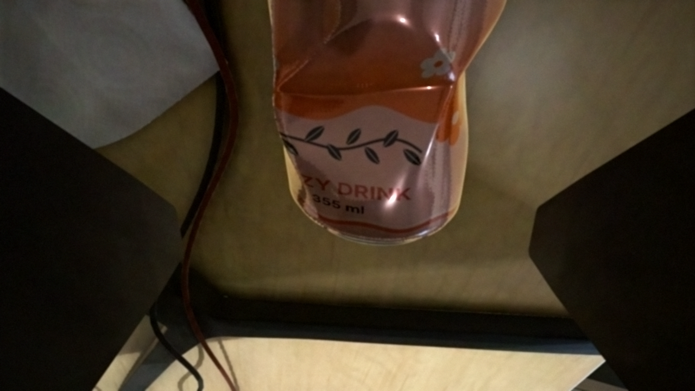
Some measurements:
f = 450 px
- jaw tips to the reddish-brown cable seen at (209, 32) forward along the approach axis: 4 in
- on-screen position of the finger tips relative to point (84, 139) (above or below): below
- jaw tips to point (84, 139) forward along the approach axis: 5 in
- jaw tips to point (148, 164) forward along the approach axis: 6 in
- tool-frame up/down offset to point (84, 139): down: 1 in
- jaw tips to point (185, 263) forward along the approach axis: 6 in
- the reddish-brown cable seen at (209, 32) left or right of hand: left
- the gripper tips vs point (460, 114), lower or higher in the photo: lower
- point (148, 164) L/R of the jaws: left
